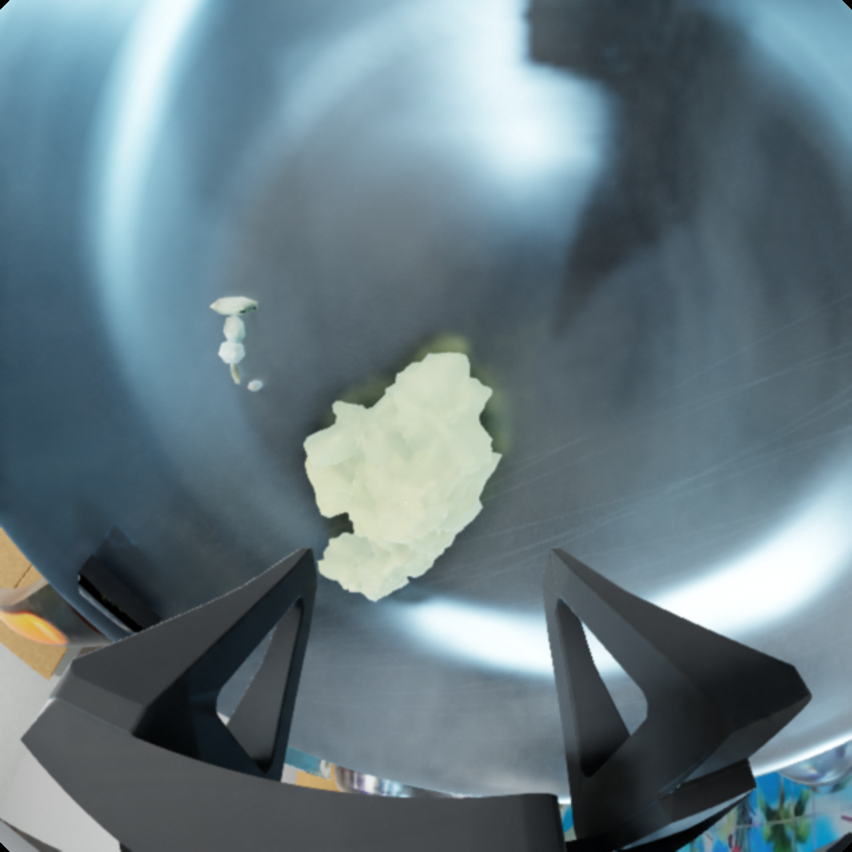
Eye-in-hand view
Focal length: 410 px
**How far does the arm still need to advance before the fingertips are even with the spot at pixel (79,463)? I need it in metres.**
0.006 metres

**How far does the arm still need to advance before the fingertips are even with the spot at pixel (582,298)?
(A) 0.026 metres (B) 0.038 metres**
B

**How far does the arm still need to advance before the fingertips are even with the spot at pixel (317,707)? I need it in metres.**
0.006 metres

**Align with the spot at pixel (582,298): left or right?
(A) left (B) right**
B

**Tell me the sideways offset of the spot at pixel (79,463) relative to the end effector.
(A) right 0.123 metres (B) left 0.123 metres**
B

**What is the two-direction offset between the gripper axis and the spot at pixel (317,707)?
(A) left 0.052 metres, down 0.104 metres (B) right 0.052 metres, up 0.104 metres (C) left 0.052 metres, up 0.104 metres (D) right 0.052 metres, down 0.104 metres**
A

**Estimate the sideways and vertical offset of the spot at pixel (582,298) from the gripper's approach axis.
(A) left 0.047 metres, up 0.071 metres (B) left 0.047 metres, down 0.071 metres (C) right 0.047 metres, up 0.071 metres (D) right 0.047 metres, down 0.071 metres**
C

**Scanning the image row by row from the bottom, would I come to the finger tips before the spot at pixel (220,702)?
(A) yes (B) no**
B

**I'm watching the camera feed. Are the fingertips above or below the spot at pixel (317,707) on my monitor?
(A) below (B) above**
B

